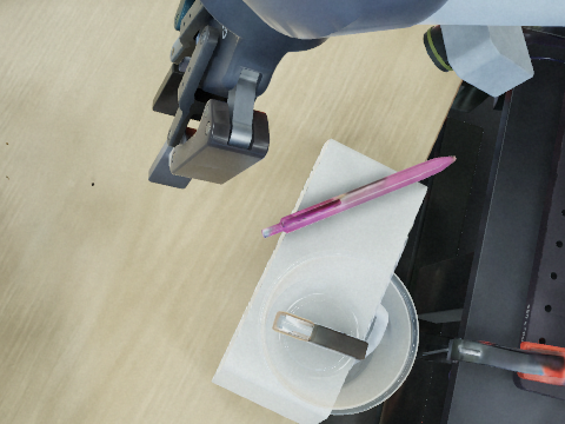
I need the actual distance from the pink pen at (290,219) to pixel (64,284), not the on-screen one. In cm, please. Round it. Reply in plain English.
My estimate is 16 centimeters.
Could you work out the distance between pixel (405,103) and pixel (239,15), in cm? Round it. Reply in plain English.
That's roughly 31 centimeters.
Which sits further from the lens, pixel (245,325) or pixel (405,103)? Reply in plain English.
pixel (405,103)
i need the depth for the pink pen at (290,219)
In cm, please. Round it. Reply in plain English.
I'd estimate 52 centimeters.
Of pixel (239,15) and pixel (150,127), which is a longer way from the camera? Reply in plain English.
It would be pixel (150,127).
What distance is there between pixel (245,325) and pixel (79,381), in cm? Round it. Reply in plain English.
About 12 centimeters, straight-line.
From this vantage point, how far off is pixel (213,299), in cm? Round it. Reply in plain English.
I'd estimate 57 centimeters.
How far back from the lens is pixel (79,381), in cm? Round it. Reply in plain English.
Looks like 54 centimeters.
